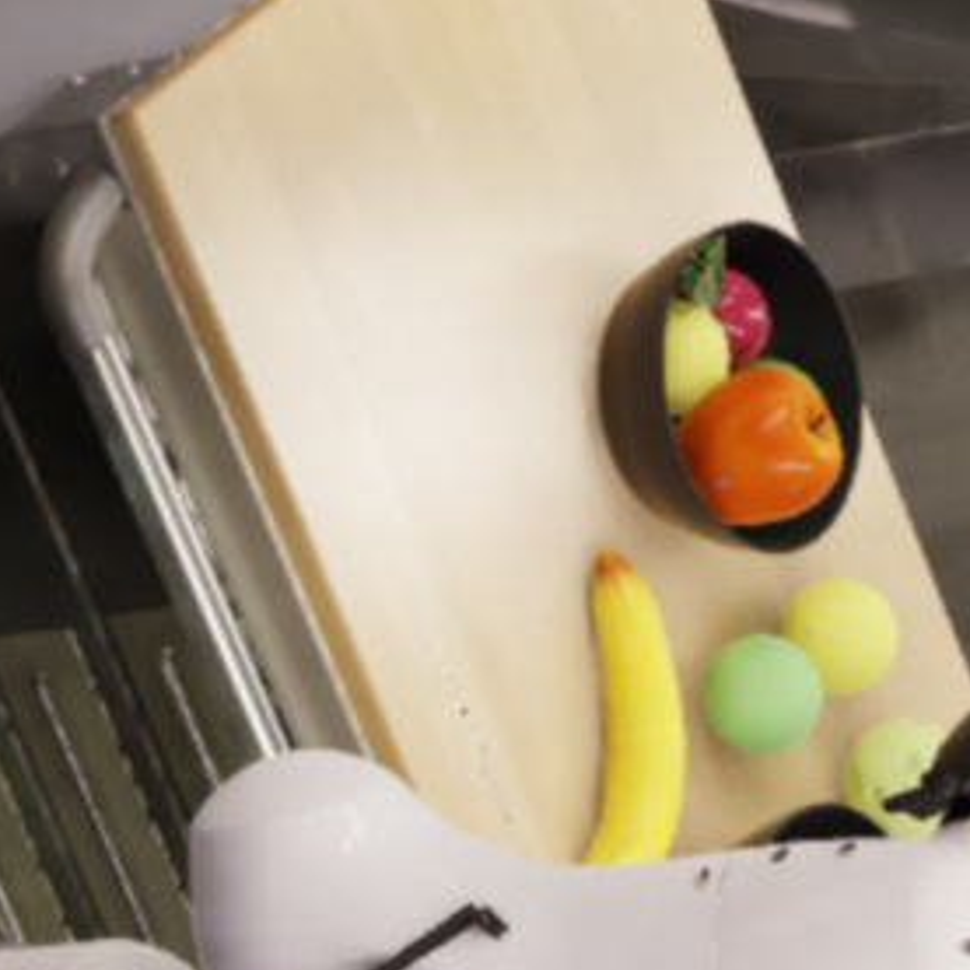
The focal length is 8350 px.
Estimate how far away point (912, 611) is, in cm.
441.7
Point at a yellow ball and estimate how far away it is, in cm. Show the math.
Pixel: (831, 614)
Edge pixels: (809, 585), (879, 679)
Size in the image = √((879 − 809)² + (679 − 585)²) = 117 px
True size ≈ 6.0 cm
Distance = focal length × true size / size in the image = 8350 × 6.0 / 117 = 428.2 cm
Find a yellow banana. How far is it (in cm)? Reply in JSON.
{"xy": [653, 768], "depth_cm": 415.9}
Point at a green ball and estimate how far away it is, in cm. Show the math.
Pixel: (761, 684)
Edge pixels: (763, 633), (763, 752)
Size in the image = 752 − 633 = 119 px
True size ≈ 6.0 cm
Distance = focal length × true size / size in the image = 8350 × 6.0 / 119 = 421.0 cm
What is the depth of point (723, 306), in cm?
421.7
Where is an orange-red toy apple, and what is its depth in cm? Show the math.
Pixel: (761, 453)
Edge pixels: (727, 378), (795, 514)
Size in the image = √((795 − 727)² + (514 − 378)²) = 152 px
True size ≈ 7.6 cm
Distance = focal length × true size / size in the image = 8350 × 7.6 / 152 = 417.5 cm
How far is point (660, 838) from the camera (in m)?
4.155
